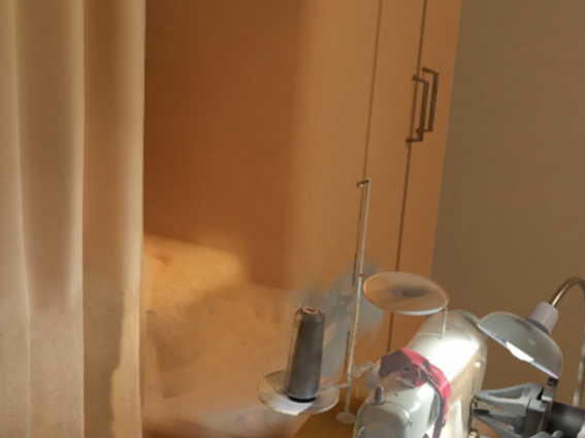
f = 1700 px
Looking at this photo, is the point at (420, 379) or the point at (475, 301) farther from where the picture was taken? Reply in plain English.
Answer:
Of the pair the point at (420, 379) and the point at (475, 301), the one farther out is the point at (475, 301).
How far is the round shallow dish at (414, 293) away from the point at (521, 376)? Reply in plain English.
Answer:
The direct distance between the round shallow dish at (414, 293) and the point at (521, 376) works out to 1.56 m.
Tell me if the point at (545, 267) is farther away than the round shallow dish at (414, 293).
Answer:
Yes.
